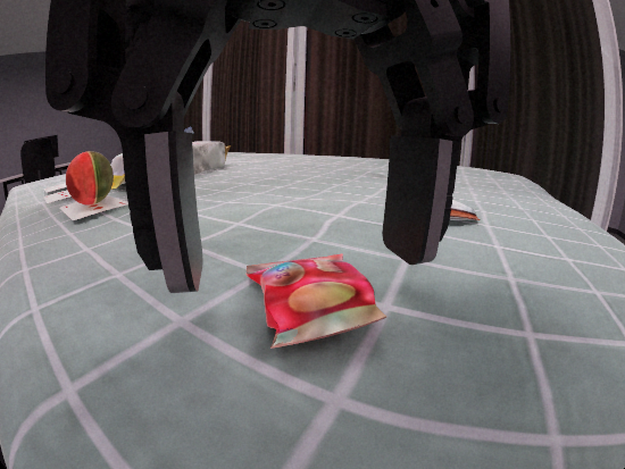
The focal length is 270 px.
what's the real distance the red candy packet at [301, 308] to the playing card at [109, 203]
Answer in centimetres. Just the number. 22.4
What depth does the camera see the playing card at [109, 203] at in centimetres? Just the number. 19.3
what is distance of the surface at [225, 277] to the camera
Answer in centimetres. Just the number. 9.5
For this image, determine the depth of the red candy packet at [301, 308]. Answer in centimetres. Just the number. 6.3
